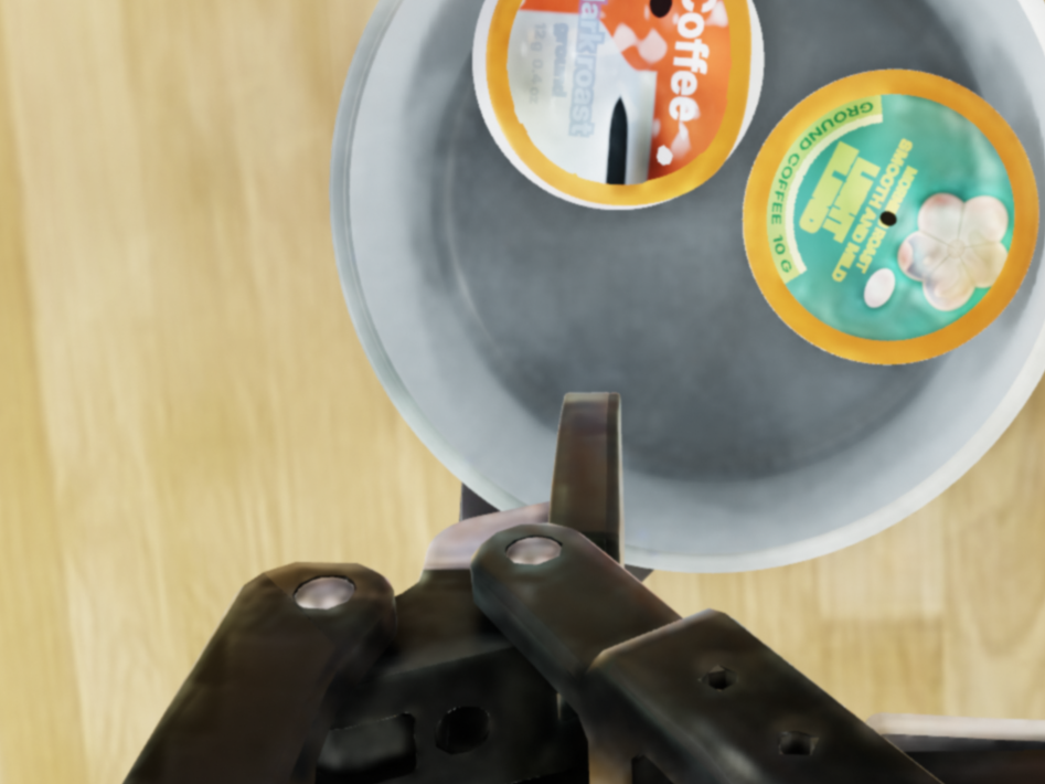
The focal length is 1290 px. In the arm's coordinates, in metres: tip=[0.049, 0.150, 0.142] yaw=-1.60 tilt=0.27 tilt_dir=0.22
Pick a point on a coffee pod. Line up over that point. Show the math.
Coffee pod: at (673, 38)
Where the gripper would land: (843, 354)
Error right in the picture ≈ -0.033 m
Error up in the picture ≈ 0.060 m
Picture right, in the arm's axes = (cos(yaw), sin(yaw)) = (cos(-1.60), sin(-1.60)) = (-0.029, -1.000)
Picture up, in the arm's axes = (-sin(yaw), cos(yaw)) = (1.000, -0.029)
Move = error right × picture right + error up × picture up = -0.033 × (-0.029, -1.000) + 0.060 × (1.000, -0.029) = (0.061, 0.031) m
New position = tip + move = (0.049, 0.150) + (0.061, 0.031) = (0.110, 0.181) m
Length of the move = √(0.061² + 0.031²) = 0.068 m
Lined up before moving (within 0.02 m)? 0.068 ≥ 0.02, so no
